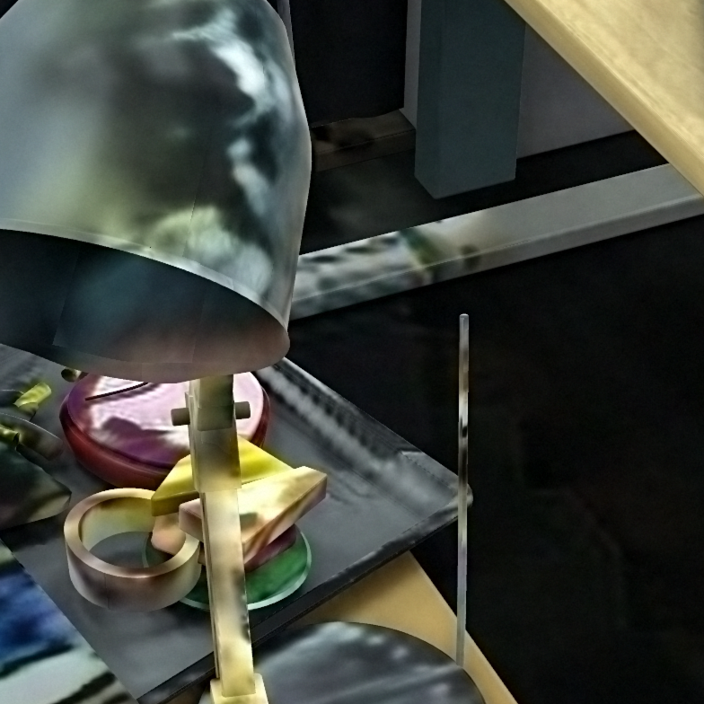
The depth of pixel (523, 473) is 8 ft.
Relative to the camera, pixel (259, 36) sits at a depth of 3 ft.
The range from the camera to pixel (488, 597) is 7 ft.
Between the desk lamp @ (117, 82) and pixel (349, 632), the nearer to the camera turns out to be the desk lamp @ (117, 82).
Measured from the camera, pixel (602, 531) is 8 ft away.
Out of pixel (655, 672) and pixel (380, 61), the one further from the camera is pixel (380, 61).
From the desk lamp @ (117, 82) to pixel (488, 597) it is 5 ft.
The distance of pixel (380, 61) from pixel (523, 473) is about 2 ft.
